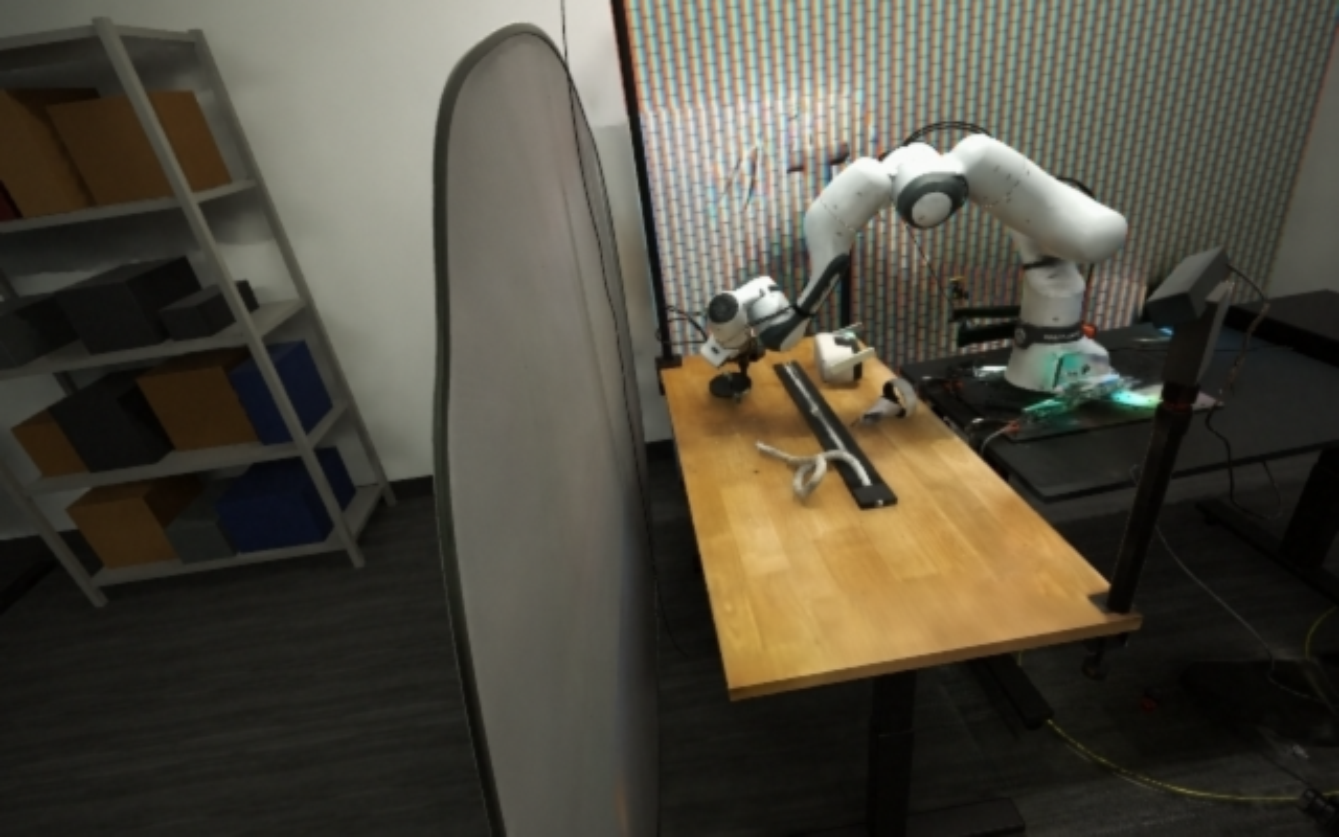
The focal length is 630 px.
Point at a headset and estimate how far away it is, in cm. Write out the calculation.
Pixel: (837, 367)
Edges: (816, 363), (873, 347)
Apparent span = √((873 - 816)² + (363 - 347)²) = 59 px
True span ≈ 14.4 cm
Depth = focal length · true span / apparent span = 630 · 14.4 / 59 = 153.8 cm
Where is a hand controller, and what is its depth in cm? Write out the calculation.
Pixel: (888, 406)
Edges: (872, 424), (910, 387)
Apparent span = √((910 - 872)² + (424 - 387)²) = 53 px
True span ≈ 11.5 cm
Depth = focal length · true span / apparent span = 630 · 11.5 / 53 = 136.7 cm
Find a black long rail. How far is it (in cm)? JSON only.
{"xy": [808, 392], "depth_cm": 159.6}
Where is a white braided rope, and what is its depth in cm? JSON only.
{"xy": [810, 461], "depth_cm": 126.2}
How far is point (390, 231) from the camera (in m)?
2.28
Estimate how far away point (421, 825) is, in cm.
151.8
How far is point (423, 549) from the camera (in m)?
2.47
